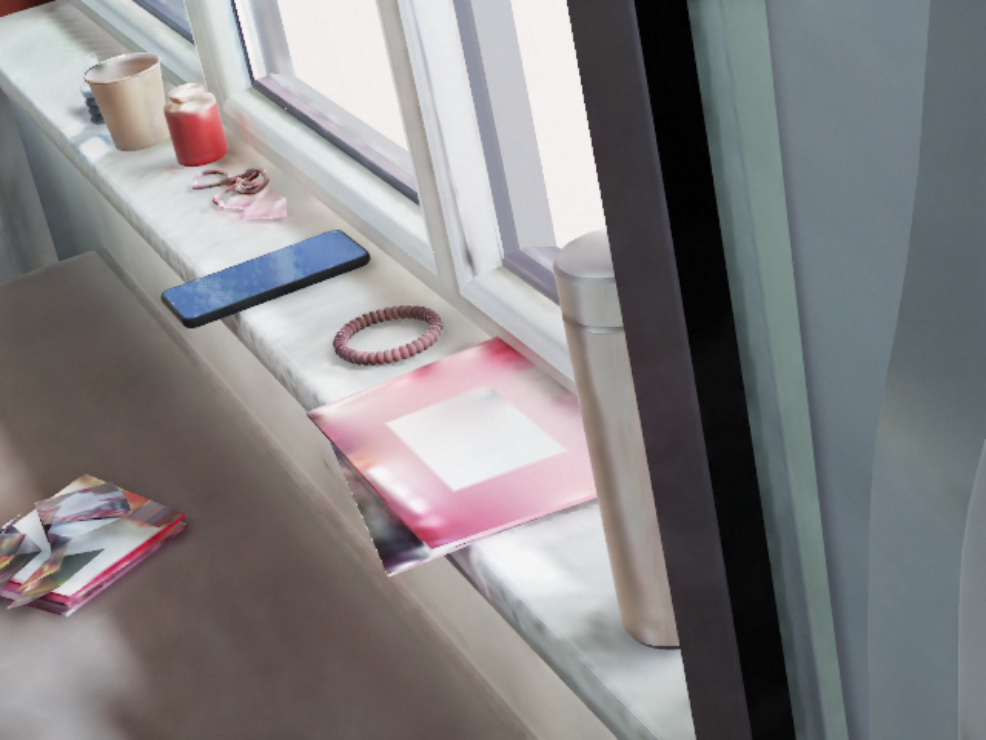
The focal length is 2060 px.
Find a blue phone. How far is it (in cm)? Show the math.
Position in the image: (308, 267)
Edges: (171, 312), (358, 244)
Apparent size = sqrt((358 - 171)**2 + (312 - 244)**2) = 199 px
True size ~ 16.3 cm
Depth = focal length * true size / apparent size = 2060 * 16.3 / 199 = 168.7 cm
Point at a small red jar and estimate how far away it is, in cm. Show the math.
Position in the image: (187, 133)
Edges: (172, 143), (223, 131)
Apparent size = sqrt((223 - 172)**2 + (143 - 131)**2) = 52 px
True size ~ 4.9 cm
Depth = focal length * true size / apparent size = 2060 * 4.9 / 52 = 194.1 cm
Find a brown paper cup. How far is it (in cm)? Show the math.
Position in the image: (139, 111)
Edges: (97, 105), (164, 98)
Apparent size = sqrt((164 - 97)**2 + (105 - 98)**2) = 67 px
True size ~ 6.5 cm
Depth = focal length * true size / apparent size = 2060 * 6.5 / 67 = 199.9 cm
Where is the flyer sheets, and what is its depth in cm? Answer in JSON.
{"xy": [475, 470], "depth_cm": 132.0}
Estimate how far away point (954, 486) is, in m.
0.543
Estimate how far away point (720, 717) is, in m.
0.968
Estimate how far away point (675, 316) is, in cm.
85.0
